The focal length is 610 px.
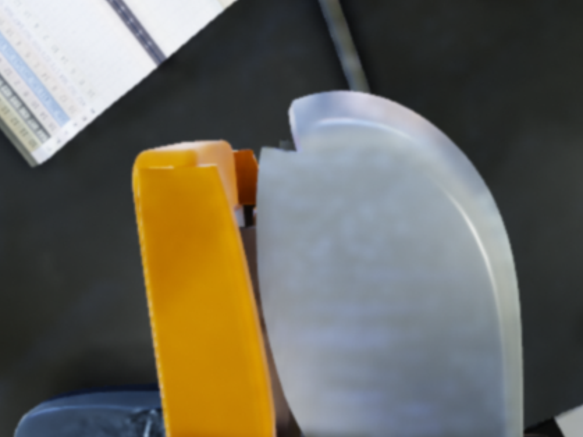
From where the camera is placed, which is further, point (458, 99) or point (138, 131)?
point (138, 131)

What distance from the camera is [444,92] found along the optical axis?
0.285 metres

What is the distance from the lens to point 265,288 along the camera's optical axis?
0.284 feet

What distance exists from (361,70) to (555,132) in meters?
0.096

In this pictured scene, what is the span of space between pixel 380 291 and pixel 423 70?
219 mm

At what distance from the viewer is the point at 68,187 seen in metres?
0.314

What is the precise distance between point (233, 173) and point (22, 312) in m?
0.264

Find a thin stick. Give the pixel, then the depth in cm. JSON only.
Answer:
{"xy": [348, 64], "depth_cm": 27.9}

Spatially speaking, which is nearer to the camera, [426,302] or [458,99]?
[426,302]

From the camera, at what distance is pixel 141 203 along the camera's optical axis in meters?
0.082

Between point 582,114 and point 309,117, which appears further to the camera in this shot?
point 582,114

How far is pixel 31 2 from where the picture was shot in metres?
0.295

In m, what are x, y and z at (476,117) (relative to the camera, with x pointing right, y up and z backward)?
(0.087, 0.047, -0.285)

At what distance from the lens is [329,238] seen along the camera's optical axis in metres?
0.085

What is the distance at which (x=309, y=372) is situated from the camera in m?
0.089

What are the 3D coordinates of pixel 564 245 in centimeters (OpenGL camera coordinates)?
(13.3, -1.3, -29.1)

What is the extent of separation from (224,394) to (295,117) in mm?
40

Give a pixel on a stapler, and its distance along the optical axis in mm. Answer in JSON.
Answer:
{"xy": [290, 283], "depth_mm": 86}

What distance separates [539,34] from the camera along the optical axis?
0.275m
